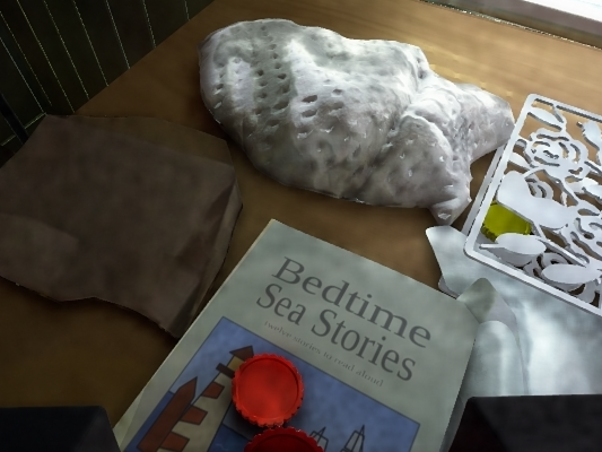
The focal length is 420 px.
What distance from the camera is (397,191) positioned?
0.948ft

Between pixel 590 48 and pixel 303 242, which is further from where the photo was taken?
pixel 590 48

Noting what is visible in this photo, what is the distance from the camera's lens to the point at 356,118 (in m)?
0.273

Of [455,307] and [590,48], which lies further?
[590,48]

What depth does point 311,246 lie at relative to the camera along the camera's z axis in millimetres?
244

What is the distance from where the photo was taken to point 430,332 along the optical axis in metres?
0.212

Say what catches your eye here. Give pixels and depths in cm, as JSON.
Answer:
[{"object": "red disc", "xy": [262, 393], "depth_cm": 19.2}, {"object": "white towel", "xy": [312, 81], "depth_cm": 29.1}, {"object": "white ornate trivet", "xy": [516, 202], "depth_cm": 24.5}, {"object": "brown paper", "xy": [146, 252], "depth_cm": 26.0}]

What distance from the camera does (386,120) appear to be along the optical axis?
0.276 metres

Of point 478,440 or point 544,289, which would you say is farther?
point 544,289

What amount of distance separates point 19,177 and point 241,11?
0.896 ft

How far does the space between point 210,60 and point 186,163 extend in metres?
0.094

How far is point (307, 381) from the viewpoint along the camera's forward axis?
0.654 ft

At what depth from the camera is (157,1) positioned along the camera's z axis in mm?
711

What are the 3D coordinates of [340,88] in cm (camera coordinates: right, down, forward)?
(2.6, -9.0, 27.8)

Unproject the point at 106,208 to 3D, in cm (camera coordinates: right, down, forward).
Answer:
(-13.1, -1.2, 27.7)

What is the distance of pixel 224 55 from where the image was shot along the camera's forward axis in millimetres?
333

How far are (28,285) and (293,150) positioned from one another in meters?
0.184

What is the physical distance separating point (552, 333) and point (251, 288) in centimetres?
15.0
